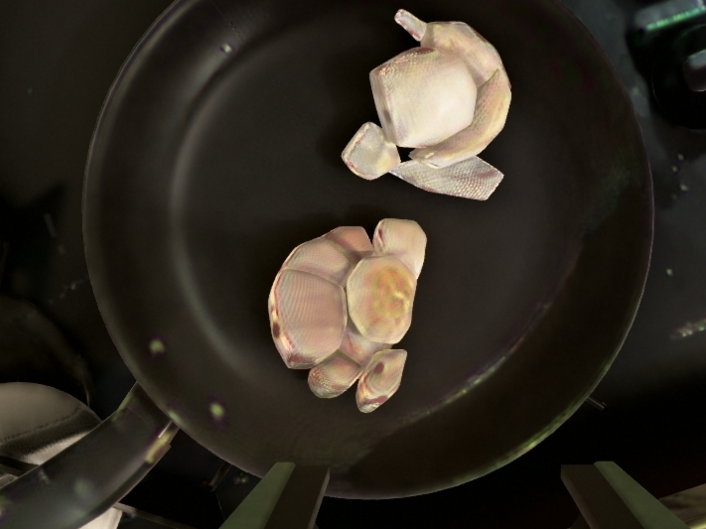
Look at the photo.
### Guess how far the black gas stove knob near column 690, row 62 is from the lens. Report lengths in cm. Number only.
25.4

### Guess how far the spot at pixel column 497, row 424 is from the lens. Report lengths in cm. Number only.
23.8

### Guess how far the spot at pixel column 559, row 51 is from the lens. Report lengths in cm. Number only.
22.7

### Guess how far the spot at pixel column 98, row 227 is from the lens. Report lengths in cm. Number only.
23.5

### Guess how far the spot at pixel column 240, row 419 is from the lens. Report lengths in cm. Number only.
24.6

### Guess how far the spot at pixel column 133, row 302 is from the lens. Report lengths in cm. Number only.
24.3

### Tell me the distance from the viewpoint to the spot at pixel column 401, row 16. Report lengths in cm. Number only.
22.7

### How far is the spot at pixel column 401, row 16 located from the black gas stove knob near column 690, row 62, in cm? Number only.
11.5

